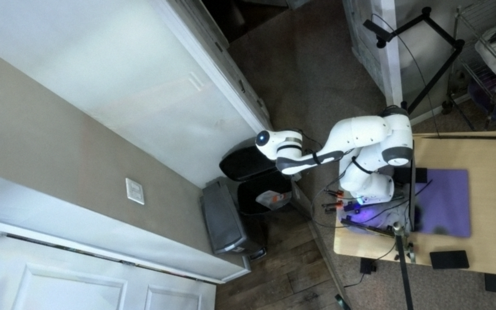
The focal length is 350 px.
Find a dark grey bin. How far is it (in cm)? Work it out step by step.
Position in the image: (217, 220)
Edge pixels: (217, 181), (242, 256)
Size in the image = sqrt((242 - 217)^2 + (256 - 181)^2) = 79 px
Actual size ≈ 56.9 cm
Distance from the camera = focal length * actual size / size in the image = 350 * 56.9 / 79 = 252.1 cm
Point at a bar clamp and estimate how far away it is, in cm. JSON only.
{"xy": [327, 210], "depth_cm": 196.3}
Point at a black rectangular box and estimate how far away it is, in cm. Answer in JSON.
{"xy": [459, 262], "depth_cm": 152.7}
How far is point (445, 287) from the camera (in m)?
2.166
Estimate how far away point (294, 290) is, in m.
2.537
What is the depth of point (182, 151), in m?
2.163
